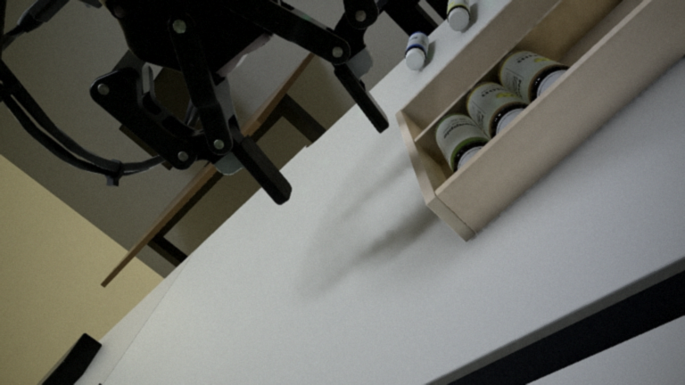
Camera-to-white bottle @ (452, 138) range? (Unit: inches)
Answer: 10.7 inches
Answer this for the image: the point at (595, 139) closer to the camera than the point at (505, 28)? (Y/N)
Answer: Y
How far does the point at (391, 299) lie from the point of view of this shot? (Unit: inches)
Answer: 10.5 inches
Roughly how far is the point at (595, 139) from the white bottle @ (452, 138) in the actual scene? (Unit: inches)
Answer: 2.7 inches
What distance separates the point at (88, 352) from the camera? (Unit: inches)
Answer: 42.3 inches
